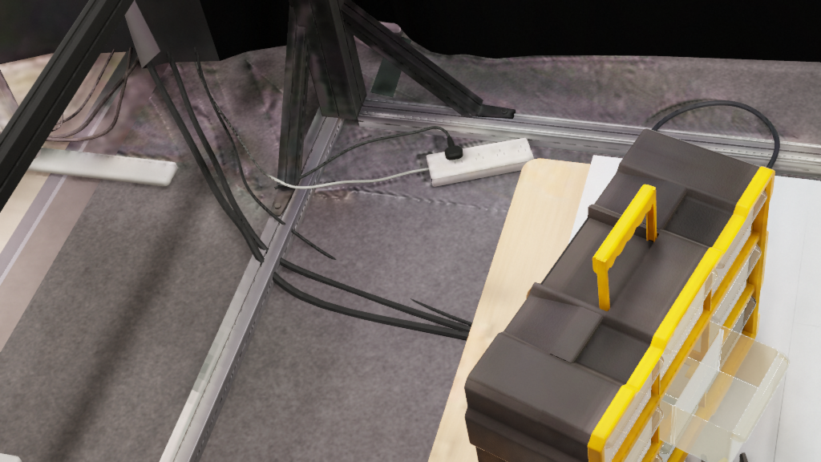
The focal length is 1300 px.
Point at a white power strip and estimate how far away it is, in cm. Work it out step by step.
Position in the image: (438, 164)
Opposite edges: (427, 164), (529, 144)
Span in the image = √((529 - 427)² + (164 - 144)²) = 104 px
Actual span ≈ 21.8 cm
Distance = focal length · actual span / span in the image = 1300 · 21.8 / 104 = 272.5 cm
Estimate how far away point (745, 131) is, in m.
2.706
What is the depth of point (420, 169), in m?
2.739
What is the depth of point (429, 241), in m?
2.630
